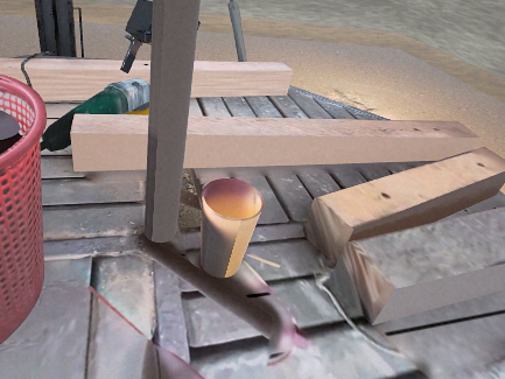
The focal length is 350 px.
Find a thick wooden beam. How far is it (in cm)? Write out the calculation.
Position in the image: (404, 138)
Edges: (331, 119), (331, 164)
Size in the image = 164 - 119 = 45 px
True size ≈ 10.3 cm
Depth = focal length · true size / size in the image = 350 · 10.3 / 45 = 80.1 cm
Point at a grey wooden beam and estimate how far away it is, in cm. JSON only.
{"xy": [436, 271], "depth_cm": 44.7}
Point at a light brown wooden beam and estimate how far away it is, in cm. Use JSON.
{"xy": [442, 197], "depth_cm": 60.2}
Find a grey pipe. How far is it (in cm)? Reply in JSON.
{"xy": [237, 29], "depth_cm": 133.1}
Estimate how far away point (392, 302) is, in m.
0.433
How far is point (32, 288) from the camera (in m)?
0.391
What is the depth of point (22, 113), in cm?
38.7
